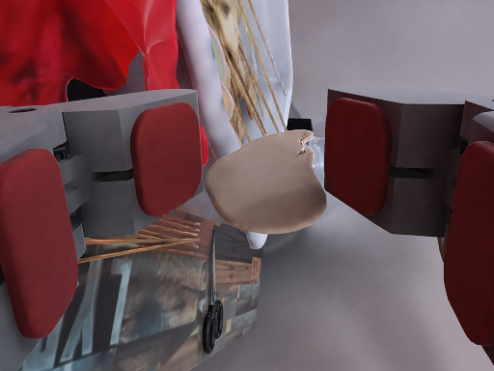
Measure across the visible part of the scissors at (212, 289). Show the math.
Physical size ≈ 16.1 cm
Opposite edges: (212, 229), (212, 349)
Size in the image = 349 − 229 = 120 px
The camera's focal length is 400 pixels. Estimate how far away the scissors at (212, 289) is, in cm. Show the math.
Distance = focal length × physical size ÷ size in the image = 400 × 16.1 ÷ 120 = 53.7 cm
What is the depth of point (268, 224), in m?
0.124
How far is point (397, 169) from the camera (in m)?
0.107
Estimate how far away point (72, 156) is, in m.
0.100
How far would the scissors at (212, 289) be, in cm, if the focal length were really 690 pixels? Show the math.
Distance = focal length × physical size ÷ size in the image = 690 × 16.1 ÷ 120 = 92.6 cm
